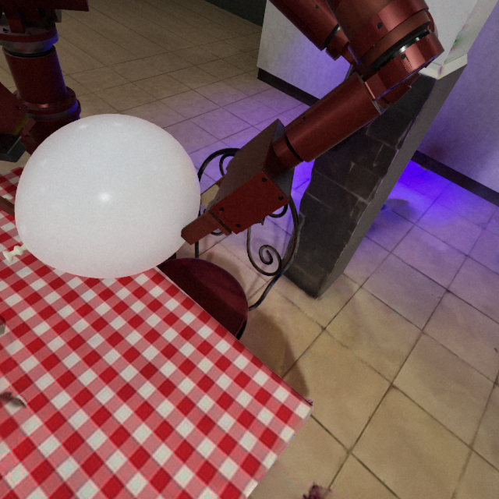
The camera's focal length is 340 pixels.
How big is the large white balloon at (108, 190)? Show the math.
Physical size ≈ 19.3 cm
Opposite edges: (91, 277), (124, 114)
Size in pixels = √((124 − 91)² + (277 − 114)²) = 166 px
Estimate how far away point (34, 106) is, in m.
0.770
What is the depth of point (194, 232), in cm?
41.8
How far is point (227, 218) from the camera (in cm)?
36.2
